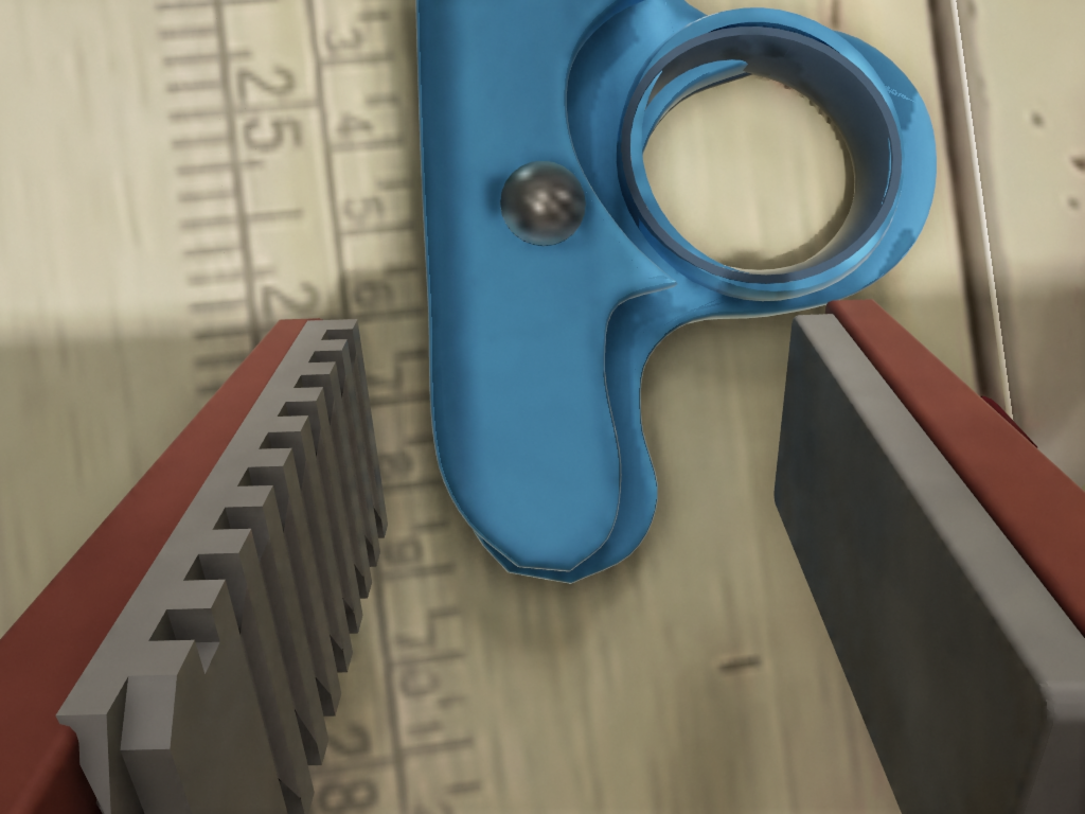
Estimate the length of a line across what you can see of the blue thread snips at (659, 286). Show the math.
Actual size ~ 5.0 cm
Opposite edges: (427, 293), (876, 281)
Apparent size = sqrt((876 - 427)**2 + (293 - 281)**2) = 449 px
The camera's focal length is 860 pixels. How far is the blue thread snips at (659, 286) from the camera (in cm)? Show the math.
Distance from the camera = focal length * actual size / apparent size = 860 * 5.0 / 449 = 9.6 cm
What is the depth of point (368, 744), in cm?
9.7
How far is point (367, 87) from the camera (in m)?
0.100
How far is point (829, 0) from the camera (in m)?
0.105
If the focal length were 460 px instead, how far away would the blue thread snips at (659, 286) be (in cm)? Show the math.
Distance from the camera = focal length * actual size / apparent size = 460 * 5.0 / 449 = 5.1 cm
